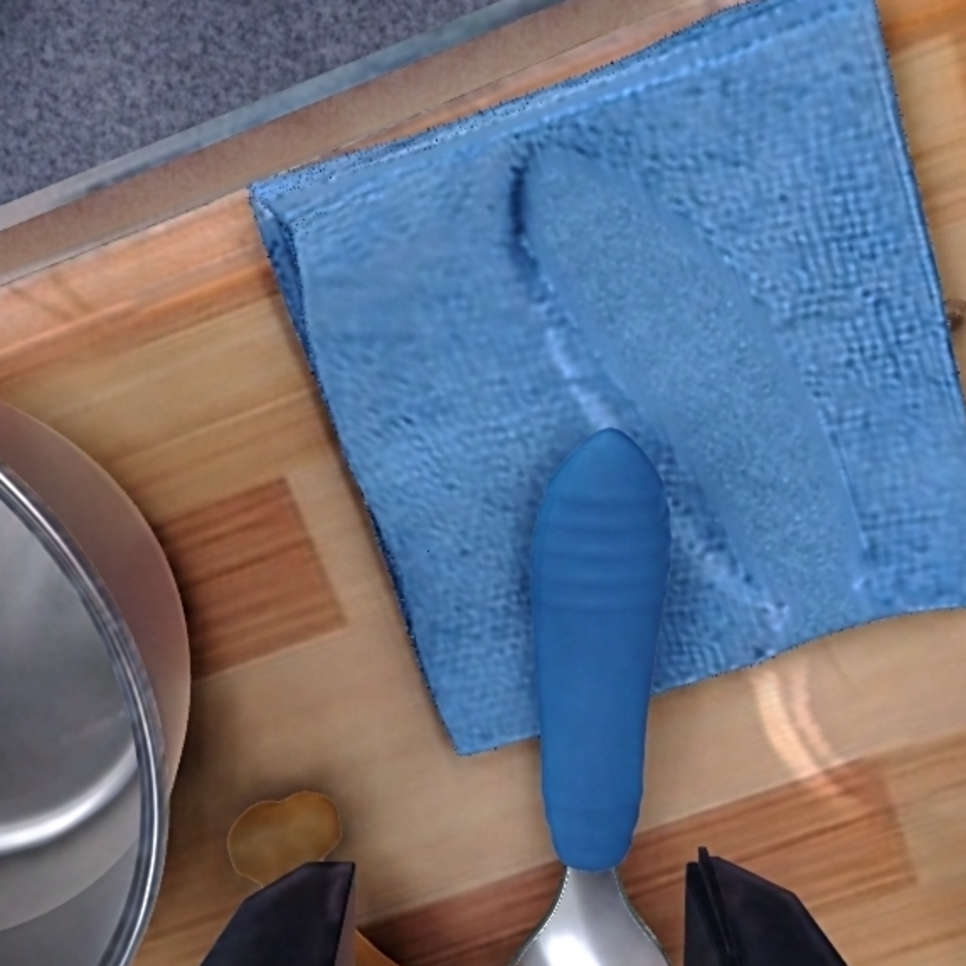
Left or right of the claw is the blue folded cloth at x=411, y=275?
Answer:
left
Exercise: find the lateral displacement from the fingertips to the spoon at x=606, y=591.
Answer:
right 0.014 m
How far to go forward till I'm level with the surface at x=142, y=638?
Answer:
0.023 m
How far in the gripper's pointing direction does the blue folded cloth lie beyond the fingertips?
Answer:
0.046 m
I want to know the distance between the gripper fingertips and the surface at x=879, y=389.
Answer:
0.099 m
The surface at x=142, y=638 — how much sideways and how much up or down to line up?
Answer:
left 0.053 m, up 0.027 m
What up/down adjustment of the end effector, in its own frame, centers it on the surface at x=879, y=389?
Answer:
up 0.058 m
